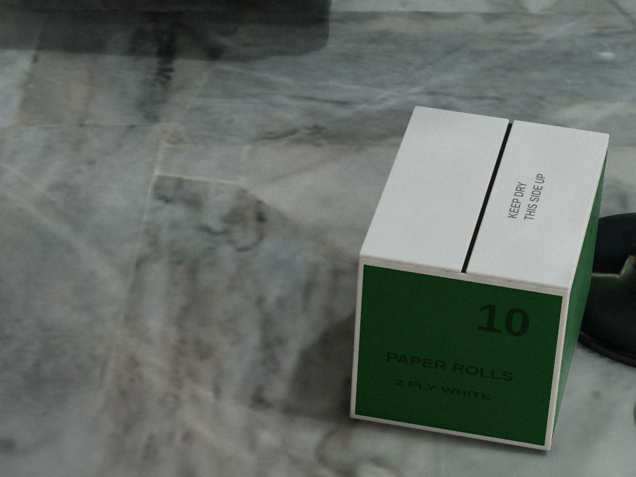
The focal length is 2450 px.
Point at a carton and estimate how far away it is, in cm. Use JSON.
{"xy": [526, 227], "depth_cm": 225.4}
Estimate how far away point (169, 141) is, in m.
2.75
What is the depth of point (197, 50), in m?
2.93
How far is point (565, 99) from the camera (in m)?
2.87
